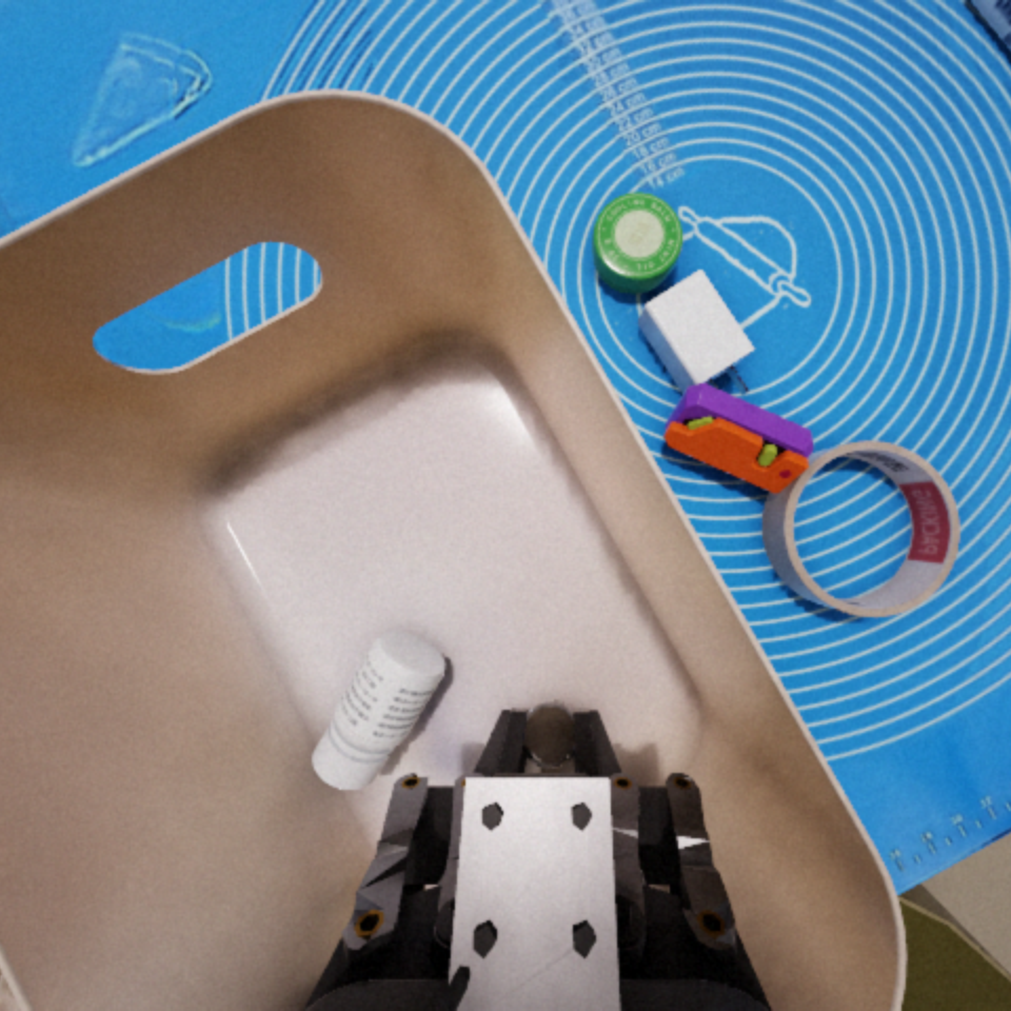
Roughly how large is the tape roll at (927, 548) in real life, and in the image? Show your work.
Real size ≈ 8.4 cm
Edges: (861, 442), (861, 617)
Apparent size = 617 - 442 = 175 px
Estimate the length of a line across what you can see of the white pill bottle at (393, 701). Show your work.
Real size ≈ 3.4 cm
Edges: (354, 677), (418, 717)
Apparent size = √((418 - 354)² + (717 - 677)²) = 75 px
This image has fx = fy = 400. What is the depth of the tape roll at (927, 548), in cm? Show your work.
Depth = focal length × real size / apparent size = 400 × 8.4 / 175 = 19.2 cm
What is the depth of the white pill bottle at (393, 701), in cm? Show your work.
Depth = focal length × real size / apparent size = 400 × 3.4 / 75 = 18.1 cm
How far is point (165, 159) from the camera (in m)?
0.10
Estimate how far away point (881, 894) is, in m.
0.10
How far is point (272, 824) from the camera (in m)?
0.16
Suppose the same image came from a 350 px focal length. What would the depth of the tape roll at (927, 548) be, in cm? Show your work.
Depth = focal length × real size / apparent size = 350 × 8.4 / 175 = 16.8 cm
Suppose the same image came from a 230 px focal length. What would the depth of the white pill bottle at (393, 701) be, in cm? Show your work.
Depth = focal length × real size / apparent size = 230 × 3.4 / 75 = 10.4 cm
